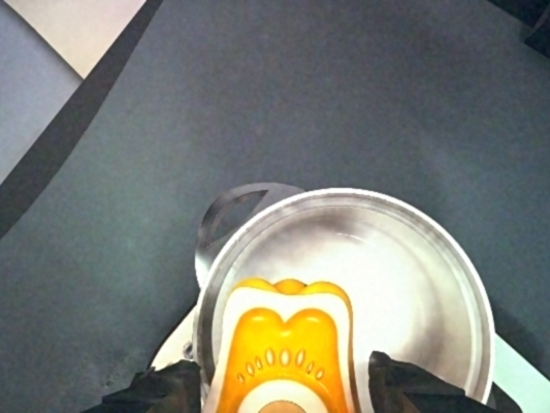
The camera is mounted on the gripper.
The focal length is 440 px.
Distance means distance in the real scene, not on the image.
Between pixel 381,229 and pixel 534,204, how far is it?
Around 4.6 inches.

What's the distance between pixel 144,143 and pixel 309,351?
Around 7.9 inches.

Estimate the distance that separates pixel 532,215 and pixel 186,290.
Around 8.5 inches.

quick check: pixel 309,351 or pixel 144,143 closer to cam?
Pixel 309,351.

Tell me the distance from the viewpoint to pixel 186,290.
Around 10.4 inches.

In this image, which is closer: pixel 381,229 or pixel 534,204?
Pixel 381,229.

